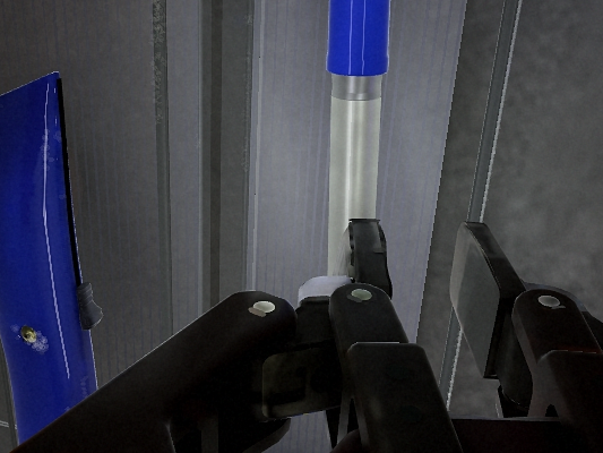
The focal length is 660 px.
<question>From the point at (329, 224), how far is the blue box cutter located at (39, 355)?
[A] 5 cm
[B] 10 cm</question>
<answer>B</answer>
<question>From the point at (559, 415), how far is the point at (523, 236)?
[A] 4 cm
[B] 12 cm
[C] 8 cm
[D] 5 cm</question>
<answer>B</answer>
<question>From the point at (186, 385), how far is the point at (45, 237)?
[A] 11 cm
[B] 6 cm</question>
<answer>A</answer>
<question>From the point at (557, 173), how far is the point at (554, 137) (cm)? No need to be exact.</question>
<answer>1 cm</answer>
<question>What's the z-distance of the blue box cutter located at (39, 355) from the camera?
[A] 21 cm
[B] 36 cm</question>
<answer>A</answer>
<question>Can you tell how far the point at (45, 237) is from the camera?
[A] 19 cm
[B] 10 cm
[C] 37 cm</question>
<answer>A</answer>
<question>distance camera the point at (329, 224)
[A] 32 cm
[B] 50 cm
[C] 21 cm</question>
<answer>C</answer>
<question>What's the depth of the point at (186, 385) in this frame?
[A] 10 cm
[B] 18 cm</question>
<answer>A</answer>
